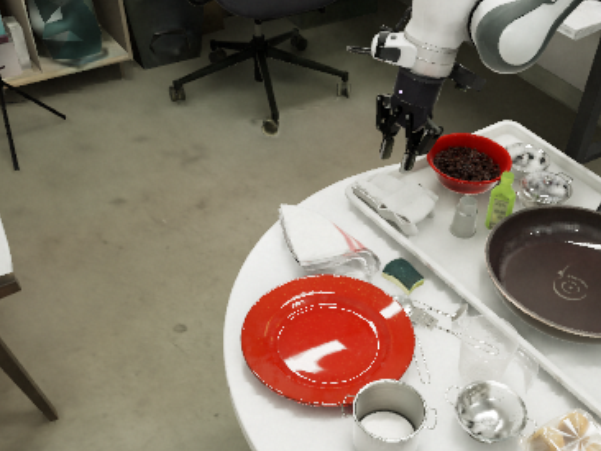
1. The dark frying pan at (549, 287) vs the small metal bowl at (478, 412): is the first one farther from the camera?
Yes
2. is the point at (243, 391) more distant from the lens than the point at (102, 340)
No
3. Depth check: which is nearer the camera, the point at (463, 410) or the point at (50, 228)?
The point at (463, 410)
4. i need the depth for the point at (455, 115)
297.5 centimetres
5. Let me know the depth of the point at (389, 310).
111.9 centimetres
6. please estimate depth for the point at (96, 271)
226.1 centimetres
7. Tell me the distance between the dark frying pan at (549, 287) and the small metal bowl at (478, 412).
29.6 centimetres
